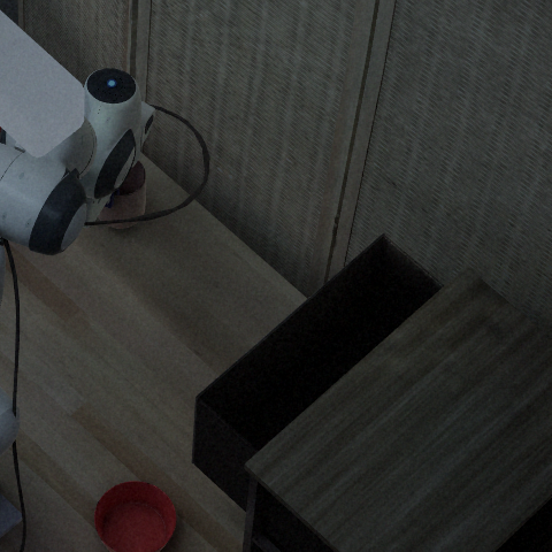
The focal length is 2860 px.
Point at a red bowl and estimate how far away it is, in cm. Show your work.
Location: (146, 505)
Edge pixels: (94, 516), (175, 516)
Size in pixels = 175 − 94 = 81 px
True size ≈ 11.7 cm
Distance from the camera = focal length × true size / size in pixels = 2860 × 11.7 / 81 = 413.1 cm
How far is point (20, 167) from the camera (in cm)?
363.2
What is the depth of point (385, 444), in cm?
369.1
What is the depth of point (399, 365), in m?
3.748
